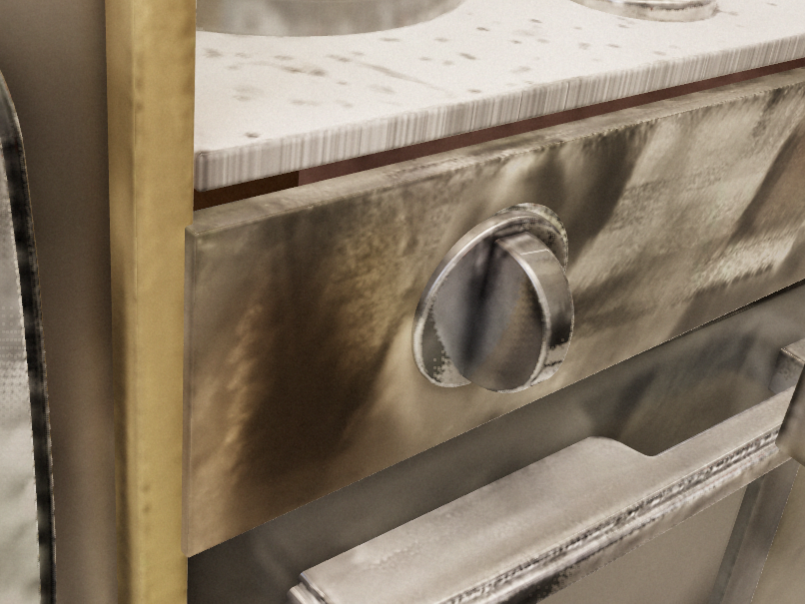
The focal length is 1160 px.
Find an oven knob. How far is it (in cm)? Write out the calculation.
Position in the image: (469, 326)
Opposite edges: (486, 389), (504, 212)
Size in the image = √((504 - 486)² + (389 - 212)²) = 178 px
True size ≈ 4.6 cm
Depth = focal length × true size / size in the image = 1160 × 4.6 / 178 = 30.0 cm
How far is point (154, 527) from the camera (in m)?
0.252
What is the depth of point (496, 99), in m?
0.269
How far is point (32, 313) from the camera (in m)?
0.177
